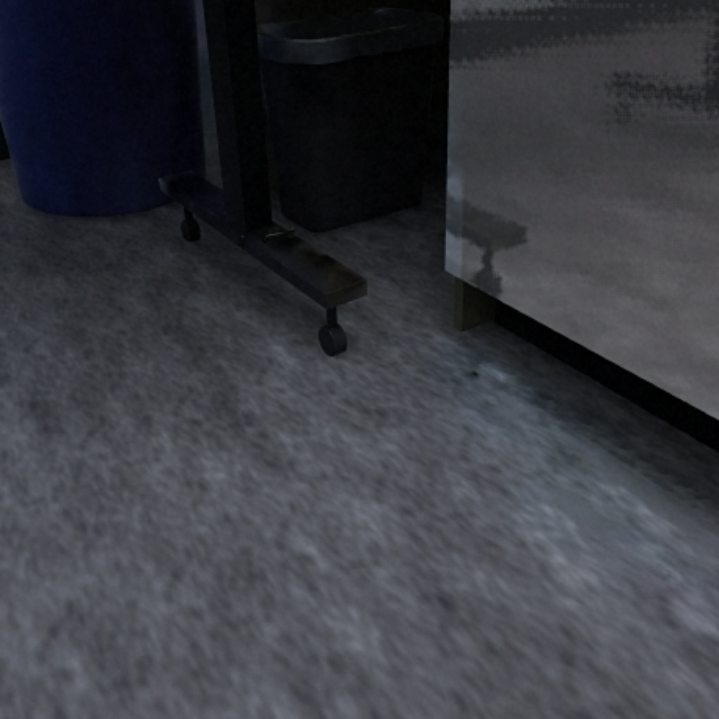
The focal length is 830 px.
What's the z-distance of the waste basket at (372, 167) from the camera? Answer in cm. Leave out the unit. 163
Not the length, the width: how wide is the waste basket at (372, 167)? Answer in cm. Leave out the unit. 32
